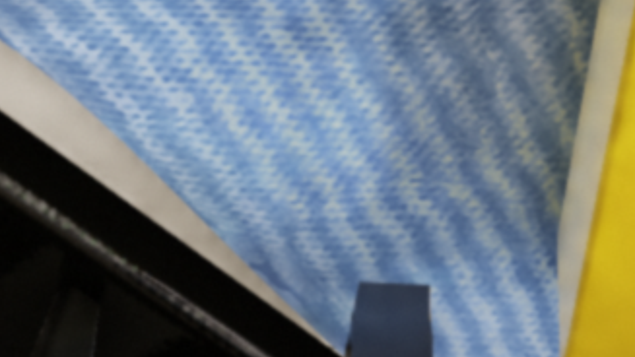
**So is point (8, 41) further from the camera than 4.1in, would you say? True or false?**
true

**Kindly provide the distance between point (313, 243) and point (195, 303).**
3.6cm

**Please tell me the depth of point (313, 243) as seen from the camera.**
26.0cm

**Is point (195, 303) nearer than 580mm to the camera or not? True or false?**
true

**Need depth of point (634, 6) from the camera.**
18.6cm

